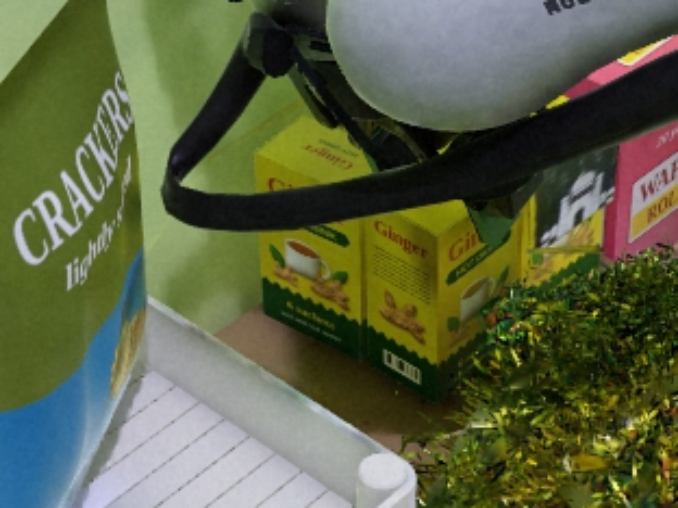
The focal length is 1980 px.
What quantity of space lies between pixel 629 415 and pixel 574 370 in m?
0.044

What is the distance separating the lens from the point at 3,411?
29.04 inches

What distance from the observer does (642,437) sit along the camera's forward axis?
960mm

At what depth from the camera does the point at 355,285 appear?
1.047 meters

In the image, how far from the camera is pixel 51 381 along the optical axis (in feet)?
2.444

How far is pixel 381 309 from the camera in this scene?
104.6cm

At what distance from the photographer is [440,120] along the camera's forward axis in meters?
0.708

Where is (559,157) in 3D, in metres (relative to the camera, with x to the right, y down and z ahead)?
(0.079, -0.035, 0.714)

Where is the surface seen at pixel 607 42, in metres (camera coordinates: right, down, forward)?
(0.090, -0.071, 0.671)

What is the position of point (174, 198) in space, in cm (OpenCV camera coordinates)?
(-7.3, -2.5, 87.5)

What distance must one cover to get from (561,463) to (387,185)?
9.18 inches

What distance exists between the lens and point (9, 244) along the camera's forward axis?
2.313 feet

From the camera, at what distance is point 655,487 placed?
0.949 meters

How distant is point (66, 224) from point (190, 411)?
0.605 feet

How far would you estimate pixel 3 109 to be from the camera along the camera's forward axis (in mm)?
711
